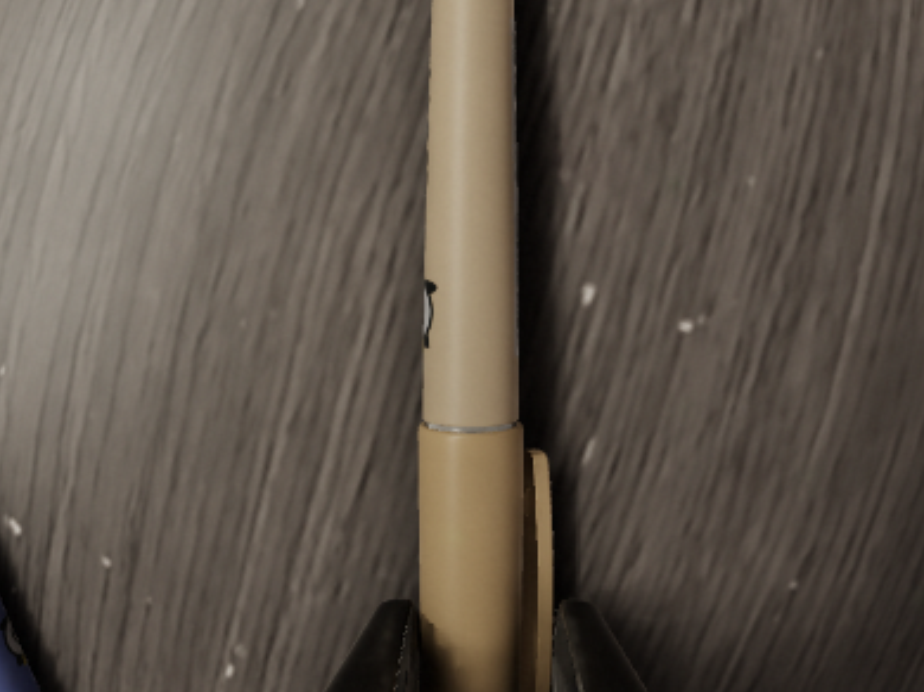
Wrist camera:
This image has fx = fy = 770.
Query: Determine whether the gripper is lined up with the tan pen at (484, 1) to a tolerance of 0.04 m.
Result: No.
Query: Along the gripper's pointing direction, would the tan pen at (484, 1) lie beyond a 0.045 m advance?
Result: No.
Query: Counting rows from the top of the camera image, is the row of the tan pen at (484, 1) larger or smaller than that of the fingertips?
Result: Smaller.
